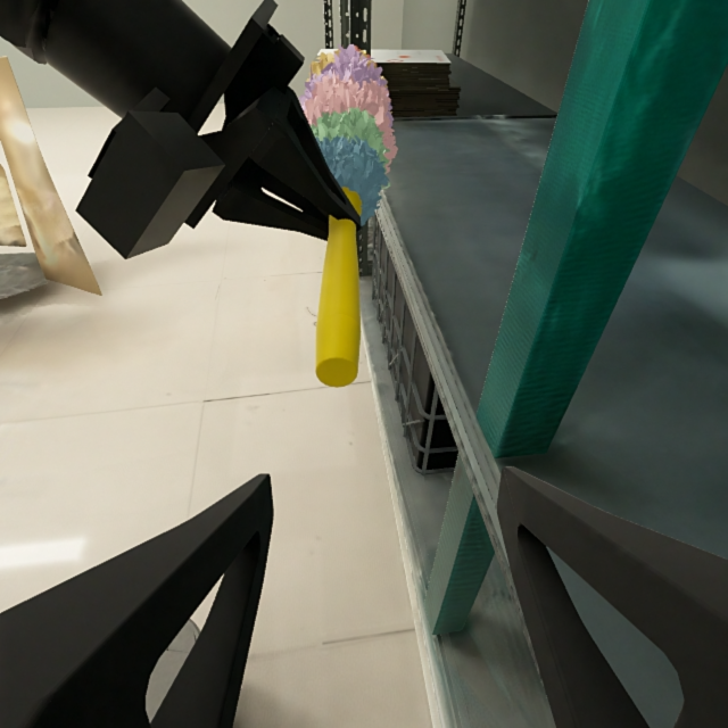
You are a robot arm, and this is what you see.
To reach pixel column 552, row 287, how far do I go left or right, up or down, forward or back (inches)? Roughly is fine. 4 inches to the right, 1 inch up and 6 inches forward
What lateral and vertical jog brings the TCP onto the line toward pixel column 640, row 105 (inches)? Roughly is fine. 5 inches to the right and 4 inches up
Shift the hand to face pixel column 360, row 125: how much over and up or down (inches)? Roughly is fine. 0 inches to the left and 5 inches up
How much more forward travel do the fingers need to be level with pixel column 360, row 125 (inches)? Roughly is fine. 10 inches
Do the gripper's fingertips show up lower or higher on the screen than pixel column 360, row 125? lower
